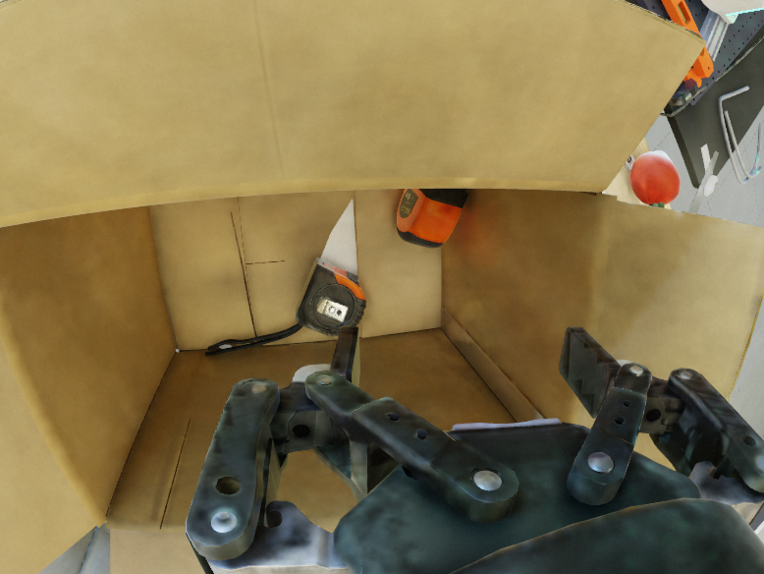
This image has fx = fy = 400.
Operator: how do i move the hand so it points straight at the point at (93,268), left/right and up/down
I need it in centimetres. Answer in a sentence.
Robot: To line the gripper up with the point at (93,268), it should move 25.3 centimeters left and 0.6 centimeters up.
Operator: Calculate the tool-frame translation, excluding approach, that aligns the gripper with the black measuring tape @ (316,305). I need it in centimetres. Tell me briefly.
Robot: The gripper should go 10.5 centimeters left and 8.0 centimeters down.
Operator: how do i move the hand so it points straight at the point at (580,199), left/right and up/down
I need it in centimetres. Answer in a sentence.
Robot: To line the gripper up with the point at (580,199), it should move 8.1 centimeters right and 5.4 centimeters up.
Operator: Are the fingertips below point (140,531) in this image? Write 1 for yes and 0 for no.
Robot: 0.
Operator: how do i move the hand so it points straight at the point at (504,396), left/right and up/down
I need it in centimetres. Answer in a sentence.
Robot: To line the gripper up with the point at (504,396), it should move 7.2 centimeters right and 12.9 centimeters down.
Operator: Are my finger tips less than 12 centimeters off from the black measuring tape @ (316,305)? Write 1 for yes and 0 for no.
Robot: 0
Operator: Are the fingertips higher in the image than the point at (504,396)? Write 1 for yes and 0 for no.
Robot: 1.
